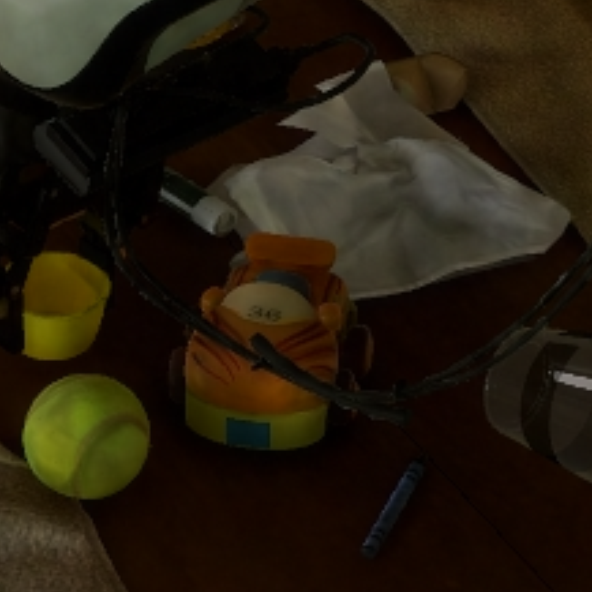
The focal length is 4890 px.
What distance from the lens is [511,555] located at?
2470 millimetres

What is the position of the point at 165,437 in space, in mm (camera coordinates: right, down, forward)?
(-68, 74, 2546)

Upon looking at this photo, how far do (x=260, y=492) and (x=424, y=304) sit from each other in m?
0.192

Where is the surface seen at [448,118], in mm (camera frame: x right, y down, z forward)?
(88, -102, 2803)

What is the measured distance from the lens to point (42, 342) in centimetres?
256.0

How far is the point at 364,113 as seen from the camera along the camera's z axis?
276.9 centimetres

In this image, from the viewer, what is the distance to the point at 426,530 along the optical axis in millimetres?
2485

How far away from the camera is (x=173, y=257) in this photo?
105.61 inches

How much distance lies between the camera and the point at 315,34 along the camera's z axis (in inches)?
113.22

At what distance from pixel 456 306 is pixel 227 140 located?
0.673 ft

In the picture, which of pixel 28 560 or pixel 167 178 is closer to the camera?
pixel 28 560

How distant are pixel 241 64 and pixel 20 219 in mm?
148

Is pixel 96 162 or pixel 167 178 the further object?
pixel 167 178

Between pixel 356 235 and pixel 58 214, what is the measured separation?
222 millimetres

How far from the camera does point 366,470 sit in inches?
99.45

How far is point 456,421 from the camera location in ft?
8.407

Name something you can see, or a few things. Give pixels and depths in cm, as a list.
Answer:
- yellow hollow cylinder (77, 296): 260.0 cm
- yellow tennis ball (75, 418): 246.1 cm
